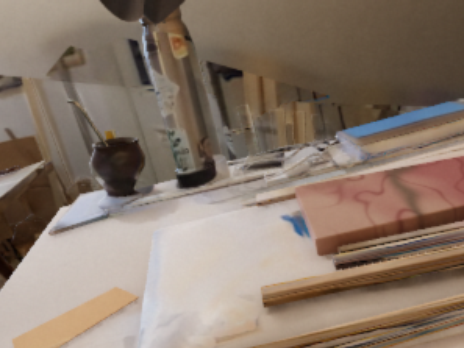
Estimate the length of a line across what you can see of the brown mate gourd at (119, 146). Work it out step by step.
Real span ≈ 7.8 cm
Endpoints: (92, 155), (138, 141)
Span in pixels = √((138 - 92)² + (155 - 141)²) = 48 px
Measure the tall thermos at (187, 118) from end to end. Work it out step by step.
Real span ≈ 25.1 cm
Endpoints: (165, 31), (205, 185)
Span in pixels = √((205 - 165)² + (185 - 31)²) = 159 px
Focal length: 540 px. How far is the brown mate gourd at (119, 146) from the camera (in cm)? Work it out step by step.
Distance from the camera = focal length × real span / span in pixels = 540 × 7.8 / 48 = 87.8 cm
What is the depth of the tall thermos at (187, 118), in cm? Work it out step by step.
Distance from the camera = focal length × real span / span in pixels = 540 × 25.1 / 159 = 85.2 cm
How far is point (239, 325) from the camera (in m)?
0.457
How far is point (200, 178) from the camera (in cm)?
90.7
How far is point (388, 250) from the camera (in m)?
0.498
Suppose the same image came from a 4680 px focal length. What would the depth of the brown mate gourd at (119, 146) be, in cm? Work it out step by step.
Distance from the camera = focal length × real span / span in pixels = 4680 × 7.8 / 48 = 760.5 cm
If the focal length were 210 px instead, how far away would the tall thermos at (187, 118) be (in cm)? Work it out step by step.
Distance from the camera = focal length × real span / span in pixels = 210 × 25.1 / 159 = 33.2 cm
